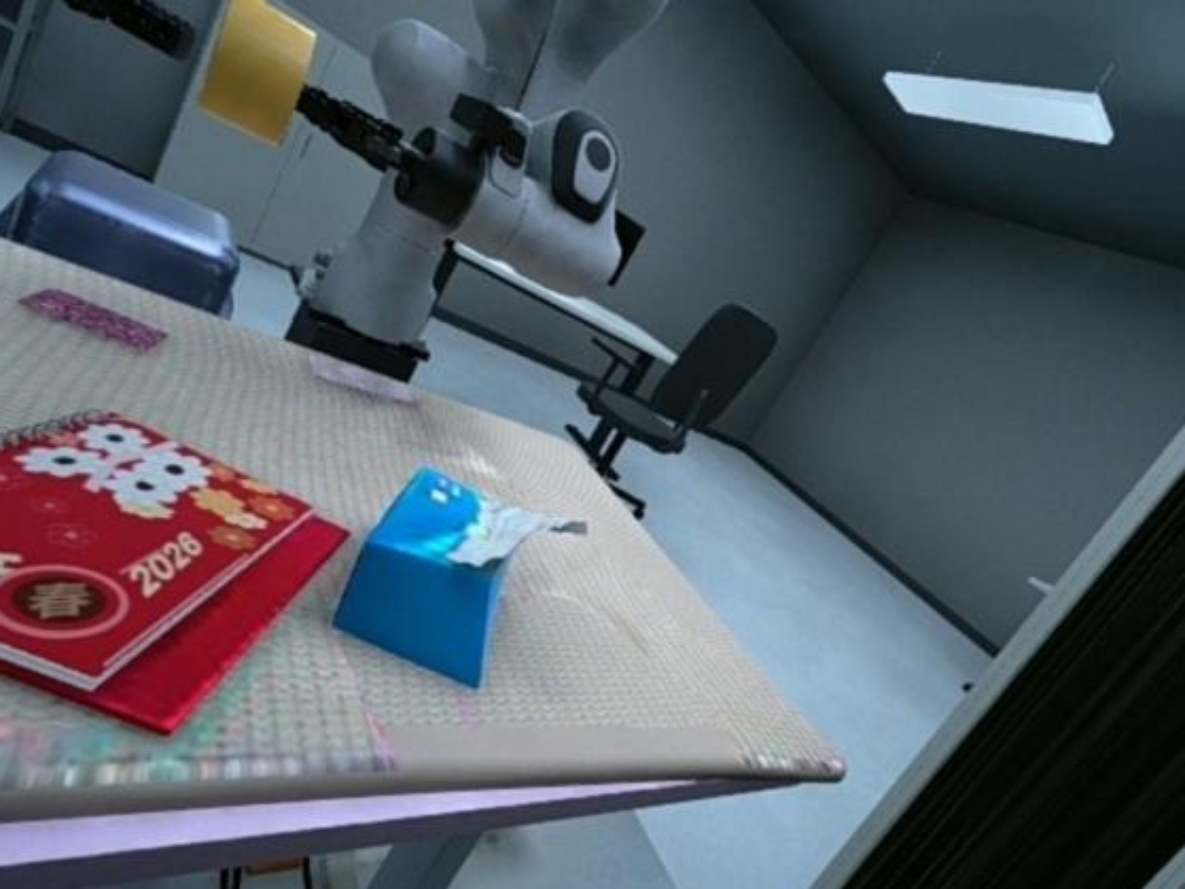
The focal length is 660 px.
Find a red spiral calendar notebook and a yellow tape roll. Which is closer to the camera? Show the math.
Red spiral calendar notebook: at (138, 601), depth ≈ 31.9 cm
Yellow tape roll: at (244, 83), depth ≈ 44.6 cm
Depths: 31.9 < 44.6
Closer: red spiral calendar notebook
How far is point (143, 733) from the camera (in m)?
0.279
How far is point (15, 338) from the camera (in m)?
0.473
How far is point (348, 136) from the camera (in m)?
0.519
